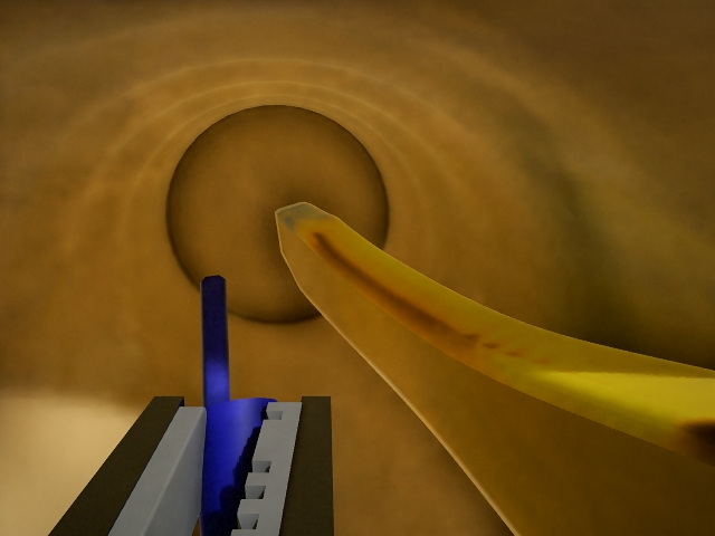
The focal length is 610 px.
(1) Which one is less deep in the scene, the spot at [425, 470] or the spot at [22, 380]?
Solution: spot at [22, 380]
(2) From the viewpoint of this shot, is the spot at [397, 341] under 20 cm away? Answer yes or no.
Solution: yes
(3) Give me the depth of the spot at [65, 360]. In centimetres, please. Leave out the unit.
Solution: 9.4
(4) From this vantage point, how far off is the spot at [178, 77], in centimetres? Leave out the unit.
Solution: 7.3
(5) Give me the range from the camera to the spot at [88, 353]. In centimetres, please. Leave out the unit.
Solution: 10.3
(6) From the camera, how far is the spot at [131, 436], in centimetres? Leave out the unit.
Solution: 6.6
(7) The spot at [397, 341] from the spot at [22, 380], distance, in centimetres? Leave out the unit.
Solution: 5.2
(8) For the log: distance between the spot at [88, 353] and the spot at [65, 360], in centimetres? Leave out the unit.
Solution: 0.8
